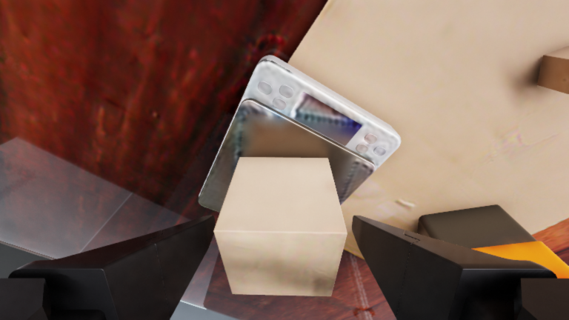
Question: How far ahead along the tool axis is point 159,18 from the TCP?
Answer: 0.9 inches forward.

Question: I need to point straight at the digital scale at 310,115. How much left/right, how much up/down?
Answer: I'd say 0.6 inches right and 2.5 inches up.

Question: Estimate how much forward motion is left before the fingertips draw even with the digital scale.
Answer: It's 0.6 inches.

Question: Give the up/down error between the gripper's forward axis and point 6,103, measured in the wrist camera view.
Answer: I'd say 2.7 inches up.

